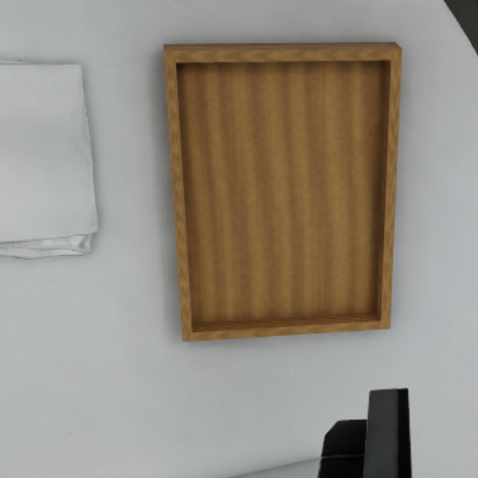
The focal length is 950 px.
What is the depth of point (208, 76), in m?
0.692
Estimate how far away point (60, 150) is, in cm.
69.8
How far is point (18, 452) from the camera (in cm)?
80.9
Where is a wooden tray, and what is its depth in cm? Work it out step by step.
Pixel: (179, 222)
Opposite edges: (168, 45), (188, 342)
Span in pixels = √((188 - 168)² + (342 - 45)²) = 298 px
Actual span ≈ 23.2 cm
Depth = focal length · actual span / span in pixels = 950 · 23.2 / 298 = 74.0 cm
